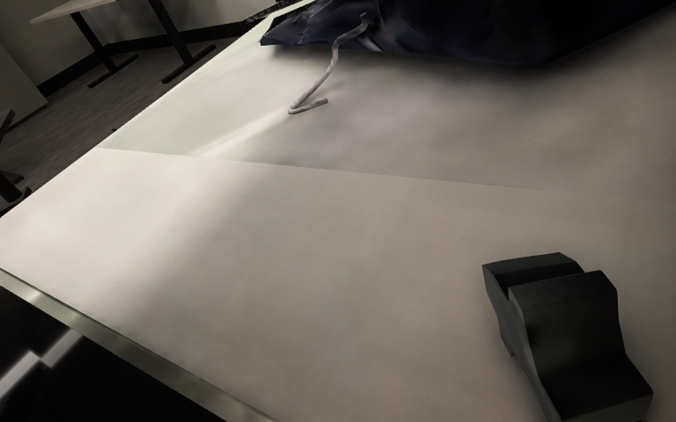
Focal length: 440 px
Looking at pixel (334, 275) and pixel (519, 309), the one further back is pixel (334, 275).
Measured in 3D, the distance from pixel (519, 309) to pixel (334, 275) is 121 mm.
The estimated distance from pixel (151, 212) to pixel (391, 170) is 200 mm.
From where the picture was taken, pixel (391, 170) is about 295 mm away.
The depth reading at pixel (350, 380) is 191 mm.
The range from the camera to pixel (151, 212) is 357 mm.
